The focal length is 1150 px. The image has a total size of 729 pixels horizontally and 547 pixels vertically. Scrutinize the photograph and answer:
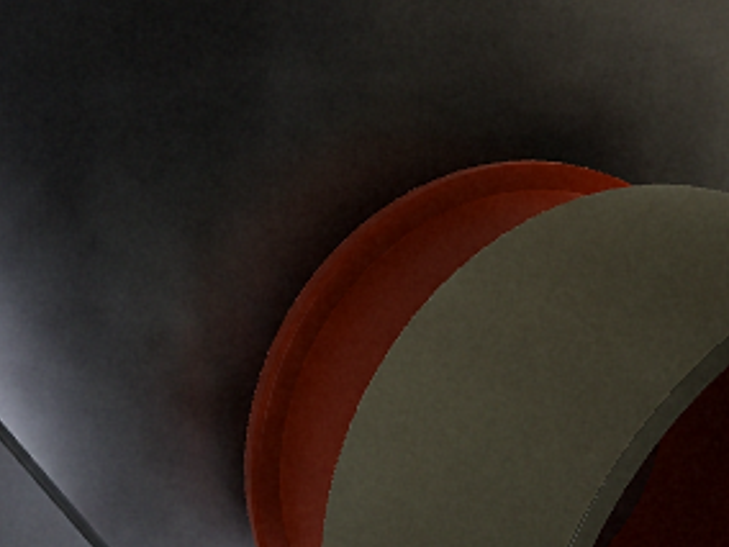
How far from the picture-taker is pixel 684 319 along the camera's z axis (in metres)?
0.093

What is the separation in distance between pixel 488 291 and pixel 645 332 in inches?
0.98

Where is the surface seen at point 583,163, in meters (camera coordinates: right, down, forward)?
(0.032, -0.016, 0.166)

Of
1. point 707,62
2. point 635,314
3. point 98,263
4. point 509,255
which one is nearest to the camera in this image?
point 635,314

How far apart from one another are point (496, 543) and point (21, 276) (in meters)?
0.073

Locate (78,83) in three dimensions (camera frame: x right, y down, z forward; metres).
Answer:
(-0.034, -0.023, 0.139)

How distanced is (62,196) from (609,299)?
0.232 feet

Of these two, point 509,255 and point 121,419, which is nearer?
point 509,255

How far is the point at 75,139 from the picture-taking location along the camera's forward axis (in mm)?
140

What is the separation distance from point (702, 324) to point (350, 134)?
2.80 inches

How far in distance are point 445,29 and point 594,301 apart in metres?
0.063

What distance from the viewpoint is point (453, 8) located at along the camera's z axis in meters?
0.154

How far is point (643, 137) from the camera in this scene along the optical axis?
0.553ft

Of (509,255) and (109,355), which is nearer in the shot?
(509,255)

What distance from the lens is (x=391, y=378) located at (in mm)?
120

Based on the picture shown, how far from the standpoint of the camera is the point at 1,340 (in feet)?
0.463

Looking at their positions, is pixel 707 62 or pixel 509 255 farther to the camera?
pixel 707 62

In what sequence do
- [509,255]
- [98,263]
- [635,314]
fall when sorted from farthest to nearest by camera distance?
[98,263]
[509,255]
[635,314]

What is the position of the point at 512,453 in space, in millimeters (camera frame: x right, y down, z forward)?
(12, 15, 97)

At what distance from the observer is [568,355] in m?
0.099

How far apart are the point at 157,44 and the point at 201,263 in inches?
1.10

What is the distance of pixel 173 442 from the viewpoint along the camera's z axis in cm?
15.1

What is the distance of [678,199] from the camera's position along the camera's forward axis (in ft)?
0.398
